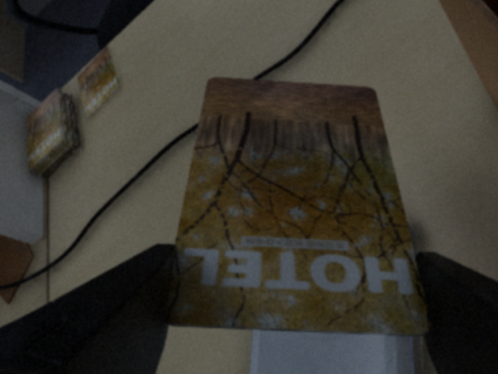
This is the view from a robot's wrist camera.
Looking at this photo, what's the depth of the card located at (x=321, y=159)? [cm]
13.2 cm
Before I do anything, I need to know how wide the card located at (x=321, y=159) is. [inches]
2.1 in
